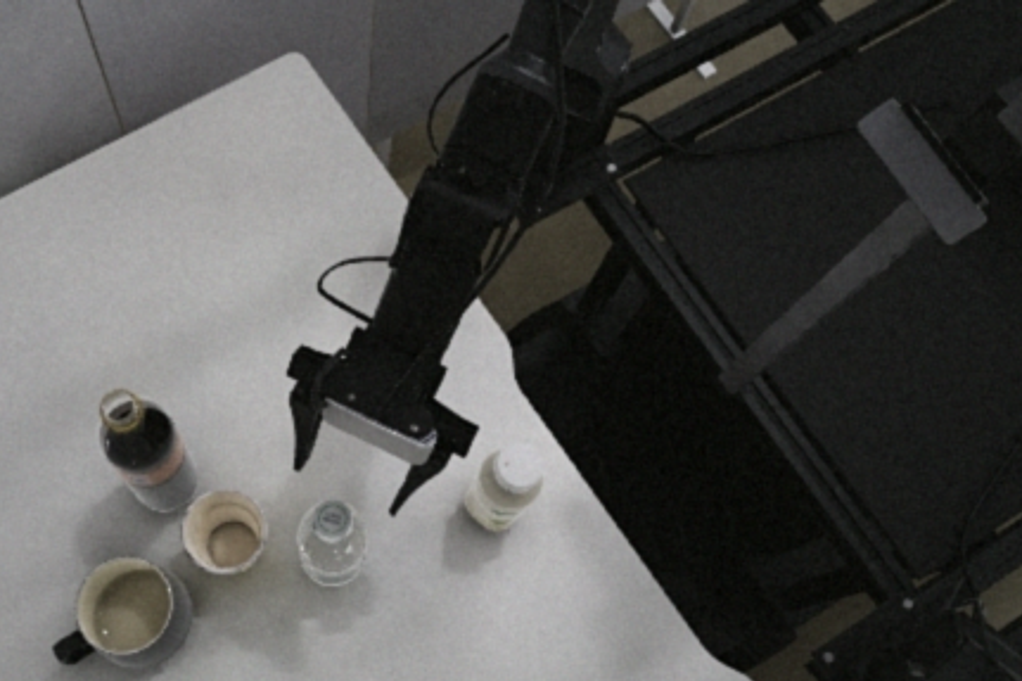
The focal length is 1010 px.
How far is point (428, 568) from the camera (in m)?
0.961
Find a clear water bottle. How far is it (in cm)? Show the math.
Pixel: (323, 558)
Edge pixels: (299, 544), (366, 544)
Size in the image = 366 - 299 = 67 px
Physical size ~ 5.6 cm
Distance = focal length * physical size / size in the image = 1010 * 5.6 / 67 = 84.4 cm
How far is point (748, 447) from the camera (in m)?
1.385
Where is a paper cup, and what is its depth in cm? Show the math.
Pixel: (221, 520)
Edge pixels: (180, 530), (267, 530)
Size in the image = 267 - 180 = 87 px
Physical size ~ 7.5 cm
Distance = focal length * physical size / size in the image = 1010 * 7.5 / 87 = 87.1 cm
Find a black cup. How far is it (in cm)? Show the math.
Pixel: (129, 615)
Edge pixels: (76, 611), (191, 615)
Size in the image = sqrt((191 - 76)**2 + (615 - 611)**2) = 115 px
Physical size ~ 9.9 cm
Distance = focal length * physical size / size in the image = 1010 * 9.9 / 115 = 86.9 cm
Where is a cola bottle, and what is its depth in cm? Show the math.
Pixel: (131, 440)
Edge pixels: (113, 467), (179, 429)
Size in the image = sqrt((179 - 113)**2 + (467 - 429)**2) = 76 px
Physical size ~ 5.9 cm
Distance = focal length * physical size / size in the image = 1010 * 5.9 / 76 = 78.4 cm
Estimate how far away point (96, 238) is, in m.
1.047
